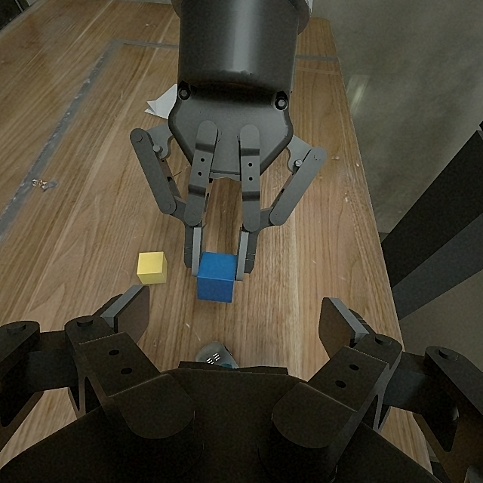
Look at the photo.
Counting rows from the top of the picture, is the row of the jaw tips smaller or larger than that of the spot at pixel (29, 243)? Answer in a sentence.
The row number is larger for the jaw tips.

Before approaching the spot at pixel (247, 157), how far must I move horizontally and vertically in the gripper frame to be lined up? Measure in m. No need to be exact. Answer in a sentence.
In gripper coordinates, pointing the fingers straight at the spot at pixel (247, 157) calls for a shift of 0.01m right and 0.08m up.

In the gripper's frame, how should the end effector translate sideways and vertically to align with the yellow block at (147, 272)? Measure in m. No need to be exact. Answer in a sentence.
To line the gripper up with the yellow block at (147, 272) in its own frame, it should move 0.09m left and 0.03m down.

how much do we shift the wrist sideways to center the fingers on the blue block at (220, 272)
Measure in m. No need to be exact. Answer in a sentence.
Laterally, the blue block at (220, 272) lies away from the gripper tips by 0.01m left.

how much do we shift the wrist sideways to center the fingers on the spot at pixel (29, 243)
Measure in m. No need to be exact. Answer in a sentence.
Laterally, the spot at pixel (29, 243) lies away from the gripper tips by 0.25m left.

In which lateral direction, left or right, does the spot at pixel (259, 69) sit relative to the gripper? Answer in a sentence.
Measured against the claw, the spot at pixel (259, 69) lies right.

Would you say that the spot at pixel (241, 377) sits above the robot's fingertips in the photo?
No.

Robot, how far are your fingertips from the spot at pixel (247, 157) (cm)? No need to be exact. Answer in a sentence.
From the fingertips, the distance to the spot at pixel (247, 157) comes to 9cm.

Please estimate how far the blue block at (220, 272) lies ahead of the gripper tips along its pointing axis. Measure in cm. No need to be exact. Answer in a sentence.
Along where the gripper points, the separation between its tips and the blue block at (220, 272) is 5cm.

